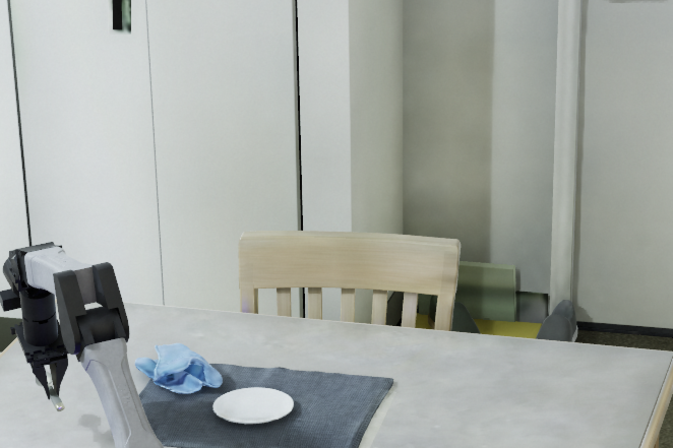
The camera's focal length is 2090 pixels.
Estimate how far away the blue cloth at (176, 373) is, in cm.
385.5
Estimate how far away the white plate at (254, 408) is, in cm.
365.8
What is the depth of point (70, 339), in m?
3.167
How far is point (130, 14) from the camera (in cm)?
513.6
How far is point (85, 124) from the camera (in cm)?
532.2
